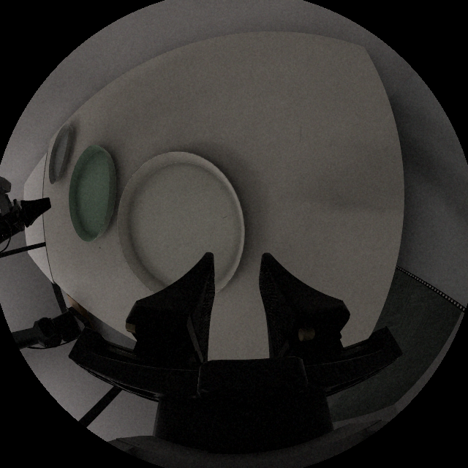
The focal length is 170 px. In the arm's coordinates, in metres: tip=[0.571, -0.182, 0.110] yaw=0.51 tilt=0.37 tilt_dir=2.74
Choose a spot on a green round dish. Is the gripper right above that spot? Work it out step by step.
Green round dish: pixel (82, 198)
Going straight down, the gripper lands at: (250, 245)
Gap right in the image ≈ -0.347 m
Gap up in the image ≈ 0.072 m
Image right, in the arm's axes = (cos(yaw), sin(yaw)) = (cos(0.51), sin(0.51)) = (0.873, 0.488)
Image up, in the arm's axes = (-sin(yaw), cos(yaw)) = (-0.488, 0.873)
Move = gap right × image right + gap up × image up = -0.347 × (0.873, 0.488) + 0.072 × (-0.488, 0.873) = (-0.338, -0.106) m
Target = tip + move = (0.571, -0.182) + (-0.338, -0.106) = (0.233, -0.288) m
Length of the move = √((-0.338)² + (-0.106)²) = 0.354 m
Lined up (within 0.02 m)? 0.354 ≥ 0.02, so no
